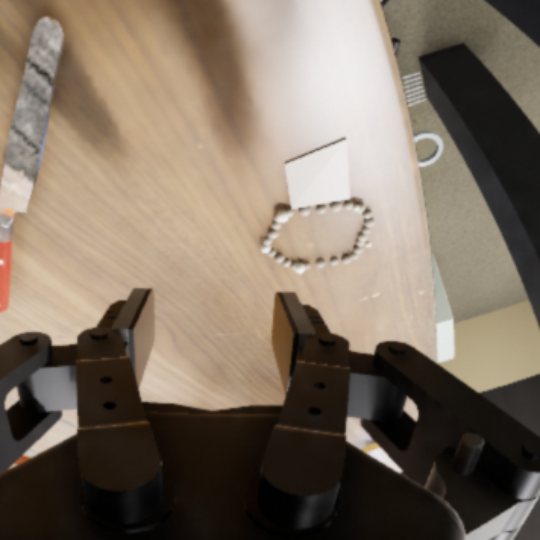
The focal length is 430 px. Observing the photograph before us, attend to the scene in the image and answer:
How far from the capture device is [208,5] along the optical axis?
0.123m

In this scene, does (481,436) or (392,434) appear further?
(392,434)

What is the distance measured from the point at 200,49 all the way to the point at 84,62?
0.143 feet

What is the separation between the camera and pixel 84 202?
0.193 m

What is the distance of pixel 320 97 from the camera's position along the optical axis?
0.157m

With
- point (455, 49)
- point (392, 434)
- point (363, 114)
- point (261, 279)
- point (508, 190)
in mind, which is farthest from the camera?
point (455, 49)

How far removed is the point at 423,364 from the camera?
105mm

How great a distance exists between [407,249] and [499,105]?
0.807 metres

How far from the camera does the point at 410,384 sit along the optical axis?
98mm

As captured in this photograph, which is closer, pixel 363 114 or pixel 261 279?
pixel 363 114

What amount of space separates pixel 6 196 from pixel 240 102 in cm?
12.0

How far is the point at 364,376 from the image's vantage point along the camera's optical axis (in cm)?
10.9

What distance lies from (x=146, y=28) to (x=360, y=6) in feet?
0.243

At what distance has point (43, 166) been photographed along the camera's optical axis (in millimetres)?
172

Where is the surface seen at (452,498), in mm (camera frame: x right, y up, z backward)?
(36, -43, -70)

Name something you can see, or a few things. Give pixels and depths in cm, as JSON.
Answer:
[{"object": "red handled utensil", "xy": [32, 91], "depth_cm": 13.7}]

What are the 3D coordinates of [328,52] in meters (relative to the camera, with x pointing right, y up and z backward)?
(0.023, 0.077, -0.141)

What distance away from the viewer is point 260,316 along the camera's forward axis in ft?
0.952
